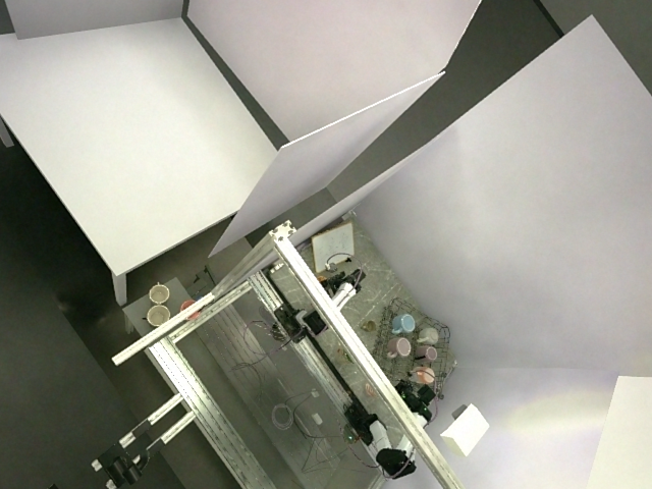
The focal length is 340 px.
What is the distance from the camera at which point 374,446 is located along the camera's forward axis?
5.642ft

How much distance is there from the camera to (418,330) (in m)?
2.10

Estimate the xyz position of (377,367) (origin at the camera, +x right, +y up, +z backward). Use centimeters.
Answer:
(11.0, -26.5, -73.8)

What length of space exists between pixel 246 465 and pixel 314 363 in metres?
0.52

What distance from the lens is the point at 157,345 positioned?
1.37 metres

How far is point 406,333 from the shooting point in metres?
2.05

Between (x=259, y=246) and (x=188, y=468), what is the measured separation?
1835 mm

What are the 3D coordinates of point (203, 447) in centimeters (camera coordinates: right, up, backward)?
(-73.2, -121.2, -198.4)

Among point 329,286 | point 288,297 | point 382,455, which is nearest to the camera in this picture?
point 382,455

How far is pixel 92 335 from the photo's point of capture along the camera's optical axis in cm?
188.6

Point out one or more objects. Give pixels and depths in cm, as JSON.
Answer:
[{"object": "grey wire dish rack", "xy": [379, 341], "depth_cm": 184.7}]

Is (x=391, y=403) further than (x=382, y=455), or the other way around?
(x=382, y=455)

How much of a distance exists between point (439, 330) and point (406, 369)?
334 mm

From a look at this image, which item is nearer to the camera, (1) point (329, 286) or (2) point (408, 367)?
(1) point (329, 286)

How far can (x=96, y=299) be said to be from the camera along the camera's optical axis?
6.408 ft

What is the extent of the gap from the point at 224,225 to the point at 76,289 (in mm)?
1005

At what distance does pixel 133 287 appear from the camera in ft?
6.80

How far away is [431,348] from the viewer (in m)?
1.97
